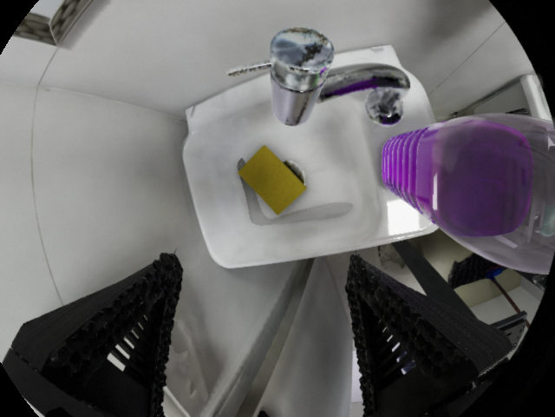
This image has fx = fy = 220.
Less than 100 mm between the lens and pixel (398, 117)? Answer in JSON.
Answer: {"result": false}
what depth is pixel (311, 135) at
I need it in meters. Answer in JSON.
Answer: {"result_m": 0.378}
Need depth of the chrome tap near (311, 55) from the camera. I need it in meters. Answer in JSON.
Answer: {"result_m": 0.080}
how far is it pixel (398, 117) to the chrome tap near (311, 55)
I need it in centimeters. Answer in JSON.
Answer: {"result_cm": 23.3}
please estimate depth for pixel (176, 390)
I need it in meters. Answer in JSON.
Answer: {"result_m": 0.146}
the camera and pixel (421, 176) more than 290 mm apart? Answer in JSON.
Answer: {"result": false}
